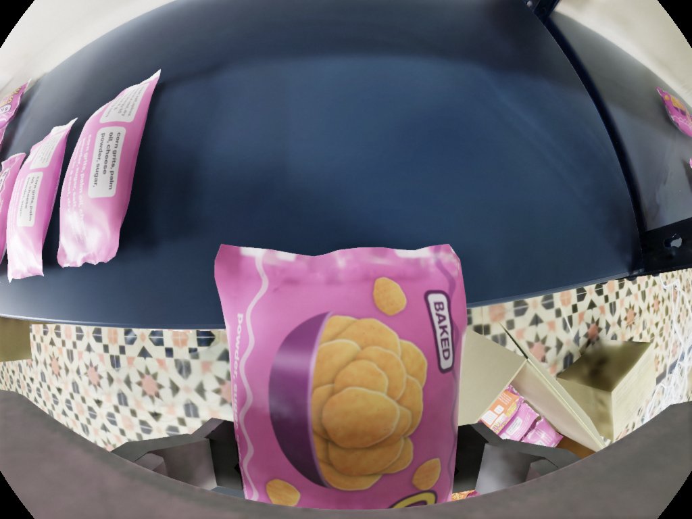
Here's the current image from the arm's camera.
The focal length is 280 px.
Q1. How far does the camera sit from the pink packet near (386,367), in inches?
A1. 2.2 inches

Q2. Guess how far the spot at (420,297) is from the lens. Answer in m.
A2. 0.071 metres

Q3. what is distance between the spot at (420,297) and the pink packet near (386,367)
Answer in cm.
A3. 2.2 centimetres

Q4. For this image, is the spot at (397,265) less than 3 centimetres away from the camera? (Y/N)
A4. N

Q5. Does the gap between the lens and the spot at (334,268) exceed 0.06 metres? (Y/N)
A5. Y

